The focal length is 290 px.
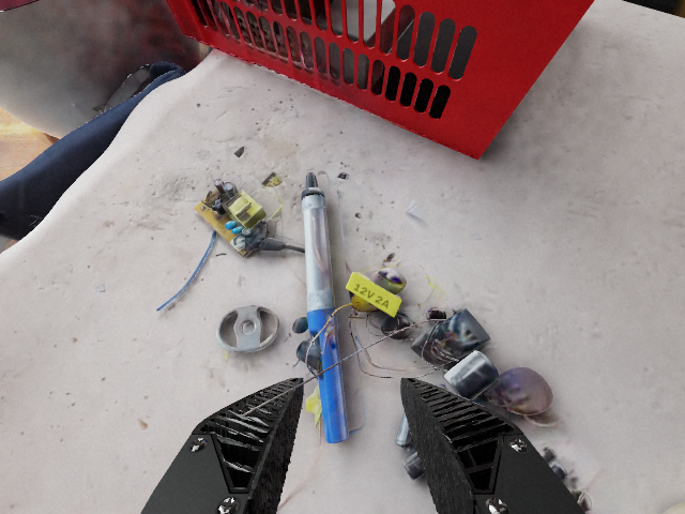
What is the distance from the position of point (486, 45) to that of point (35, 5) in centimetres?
38.5

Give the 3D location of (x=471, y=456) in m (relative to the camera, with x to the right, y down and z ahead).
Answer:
(0.036, 0.056, 0.082)

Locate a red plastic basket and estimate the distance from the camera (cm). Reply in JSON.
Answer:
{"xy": [539, 32], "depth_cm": 15.1}

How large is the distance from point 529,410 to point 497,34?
8.33 inches

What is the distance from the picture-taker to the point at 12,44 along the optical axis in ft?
0.909

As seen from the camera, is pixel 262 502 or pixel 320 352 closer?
pixel 262 502

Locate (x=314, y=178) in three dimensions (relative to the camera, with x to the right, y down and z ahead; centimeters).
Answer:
(-2.1, -5.9, 22.0)

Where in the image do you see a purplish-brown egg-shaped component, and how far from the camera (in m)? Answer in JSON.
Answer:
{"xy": [521, 384], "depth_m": 0.170}

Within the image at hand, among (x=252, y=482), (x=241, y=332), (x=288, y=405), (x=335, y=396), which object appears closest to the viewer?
(x=252, y=482)

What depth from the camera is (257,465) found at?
0.259 feet

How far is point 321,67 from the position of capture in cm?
26.1

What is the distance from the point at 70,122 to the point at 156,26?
0.159 m

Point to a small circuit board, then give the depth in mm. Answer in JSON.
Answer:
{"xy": [249, 231], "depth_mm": 204}

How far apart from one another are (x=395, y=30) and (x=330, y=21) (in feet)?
0.166

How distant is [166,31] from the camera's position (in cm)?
36.4

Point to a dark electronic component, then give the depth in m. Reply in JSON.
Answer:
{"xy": [448, 344], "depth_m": 0.176}

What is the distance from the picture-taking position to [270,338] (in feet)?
0.607

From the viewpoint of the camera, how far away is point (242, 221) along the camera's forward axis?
20.5cm

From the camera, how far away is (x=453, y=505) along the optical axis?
0.080m

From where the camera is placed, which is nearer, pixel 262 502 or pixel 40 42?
pixel 262 502

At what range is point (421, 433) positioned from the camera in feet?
0.355
